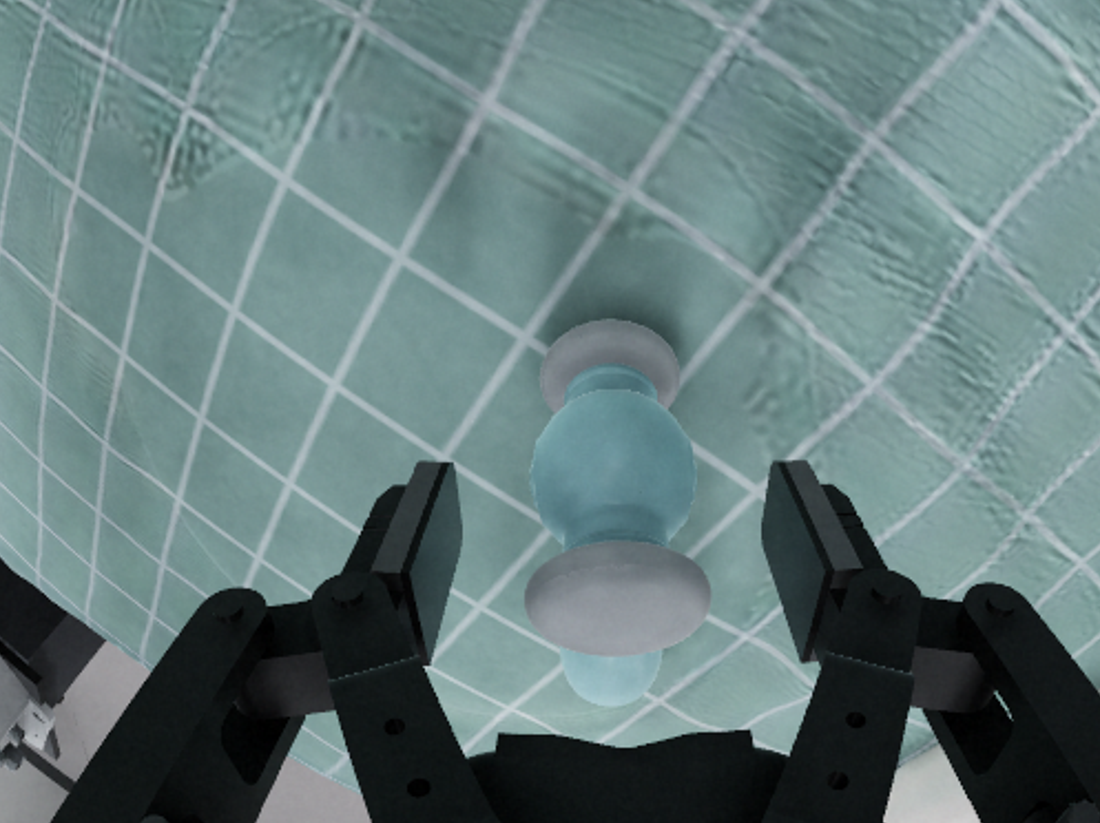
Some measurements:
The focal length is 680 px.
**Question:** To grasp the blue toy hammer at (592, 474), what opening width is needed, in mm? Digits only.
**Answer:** 31

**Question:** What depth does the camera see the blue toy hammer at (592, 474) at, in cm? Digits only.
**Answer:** 12.6

